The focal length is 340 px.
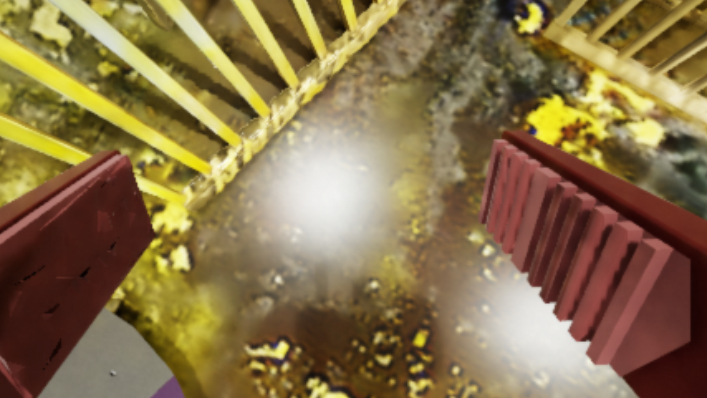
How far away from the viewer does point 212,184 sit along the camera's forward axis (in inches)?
18.46

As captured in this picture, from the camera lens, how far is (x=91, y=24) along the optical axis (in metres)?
0.268

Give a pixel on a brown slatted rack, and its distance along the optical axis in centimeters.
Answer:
(601, 55), 52.1 centimeters

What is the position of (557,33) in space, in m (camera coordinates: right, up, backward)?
(0.292, 0.237, -0.524)

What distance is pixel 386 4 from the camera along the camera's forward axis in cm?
50.1

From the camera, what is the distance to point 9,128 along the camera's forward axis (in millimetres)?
266

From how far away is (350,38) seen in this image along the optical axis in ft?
1.621

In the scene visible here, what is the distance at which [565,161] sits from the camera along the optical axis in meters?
0.061

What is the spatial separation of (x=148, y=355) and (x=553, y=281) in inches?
19.11

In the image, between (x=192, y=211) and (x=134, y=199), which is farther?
(x=192, y=211)

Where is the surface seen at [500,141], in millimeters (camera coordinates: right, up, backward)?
(31, 12, -74)

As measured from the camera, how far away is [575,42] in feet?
1.714

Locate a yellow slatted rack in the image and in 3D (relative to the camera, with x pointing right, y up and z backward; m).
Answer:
[274,120], at (-0.114, 0.110, -0.479)

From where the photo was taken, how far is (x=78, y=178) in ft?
0.190

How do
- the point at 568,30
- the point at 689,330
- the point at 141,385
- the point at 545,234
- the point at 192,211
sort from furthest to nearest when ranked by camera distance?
the point at 568,30 → the point at 192,211 → the point at 141,385 → the point at 545,234 → the point at 689,330

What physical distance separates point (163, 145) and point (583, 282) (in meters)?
0.424

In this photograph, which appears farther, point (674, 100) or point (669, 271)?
point (674, 100)

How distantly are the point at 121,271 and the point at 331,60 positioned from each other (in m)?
0.474

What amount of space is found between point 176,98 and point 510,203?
0.382 meters
